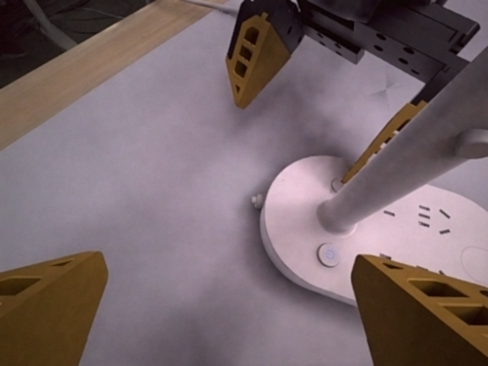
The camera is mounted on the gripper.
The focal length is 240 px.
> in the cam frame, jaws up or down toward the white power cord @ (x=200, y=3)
Up
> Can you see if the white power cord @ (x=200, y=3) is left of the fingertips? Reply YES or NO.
YES
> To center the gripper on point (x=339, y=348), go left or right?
Right
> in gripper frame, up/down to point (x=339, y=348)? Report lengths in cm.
Down 10.3 cm
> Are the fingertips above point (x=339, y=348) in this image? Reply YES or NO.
YES
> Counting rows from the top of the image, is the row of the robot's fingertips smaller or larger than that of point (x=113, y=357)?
Smaller
